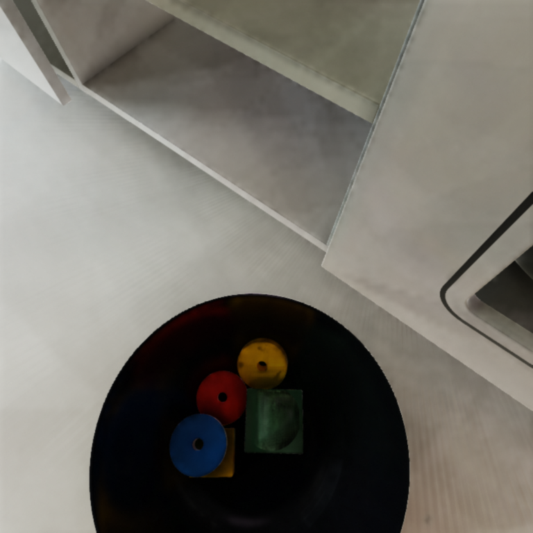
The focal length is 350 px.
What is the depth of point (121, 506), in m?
0.196
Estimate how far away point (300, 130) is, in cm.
26.7
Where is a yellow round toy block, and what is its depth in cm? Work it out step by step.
Location: (270, 351)
Edges: (237, 363), (287, 363)
Size in pixels = 287 − 237 = 50 px
True size ≈ 3.6 cm
Distance = focal length × true size / size in pixels = 350 × 3.6 / 50 = 25.2 cm
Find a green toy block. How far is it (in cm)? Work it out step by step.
Location: (274, 423)
Edges: (245, 420), (302, 422)
Size in pixels = √((302 − 245)² + (422 − 420)²) = 57 px
True size ≈ 3.7 cm
Distance = focal length × true size / size in pixels = 350 × 3.7 / 57 = 22.7 cm
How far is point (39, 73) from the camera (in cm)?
26.4
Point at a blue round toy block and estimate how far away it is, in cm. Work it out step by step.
Location: (214, 429)
Edges: (177, 424), (218, 465)
Size in pixels = √((218 − 177)² + (465 − 424)²) = 58 px
True size ≈ 3.6 cm
Distance = focal length × true size / size in pixels = 350 × 3.6 / 58 = 21.7 cm
